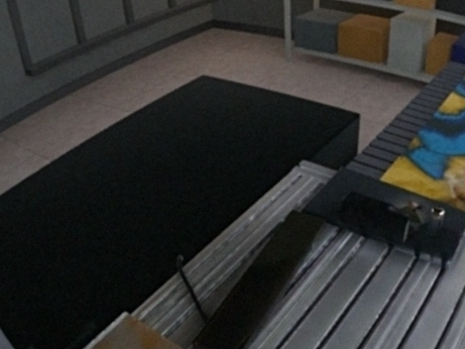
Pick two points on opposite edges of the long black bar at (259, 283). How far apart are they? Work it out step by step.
True size ≈ 5.8 cm
Edge pixels: (243, 273), (281, 298)
Size in pixels = √((281 − 243)² + (298 − 273)²) = 45 px
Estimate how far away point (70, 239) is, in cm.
77.6
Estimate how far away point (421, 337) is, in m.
0.52
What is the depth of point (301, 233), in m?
0.64
